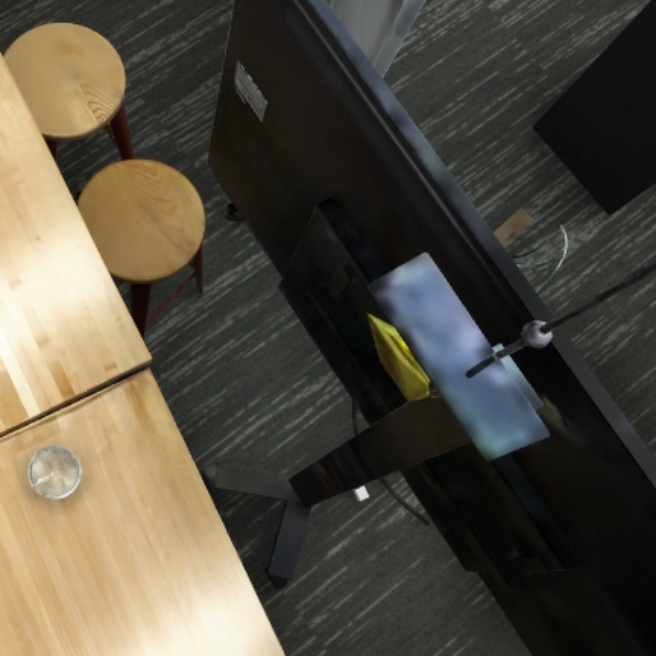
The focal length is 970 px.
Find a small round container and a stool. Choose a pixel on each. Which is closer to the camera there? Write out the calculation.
Small round container: pixel (53, 457), depth ≈ 191.5 cm
Stool: pixel (138, 204), depth ≈ 244.1 cm
Depths: 191.5 < 244.1
Answer: small round container
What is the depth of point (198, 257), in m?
2.675
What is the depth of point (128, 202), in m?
2.440
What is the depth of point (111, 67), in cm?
251.4
